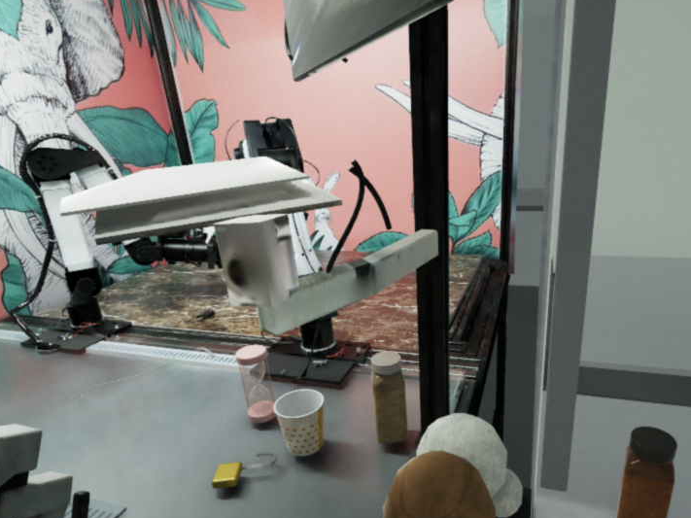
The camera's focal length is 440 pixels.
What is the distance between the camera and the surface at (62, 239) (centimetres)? ~106.2 centimetres
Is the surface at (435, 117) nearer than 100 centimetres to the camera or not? yes
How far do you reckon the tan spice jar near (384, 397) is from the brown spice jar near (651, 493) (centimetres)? ~31.1 centimetres
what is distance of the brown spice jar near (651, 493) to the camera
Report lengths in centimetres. ~38.0 centimetres
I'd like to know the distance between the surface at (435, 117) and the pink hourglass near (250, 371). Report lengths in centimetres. ~43.5 centimetres
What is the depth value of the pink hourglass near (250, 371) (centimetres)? ~65.2 centimetres
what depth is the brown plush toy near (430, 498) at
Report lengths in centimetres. ~33.9 centimetres
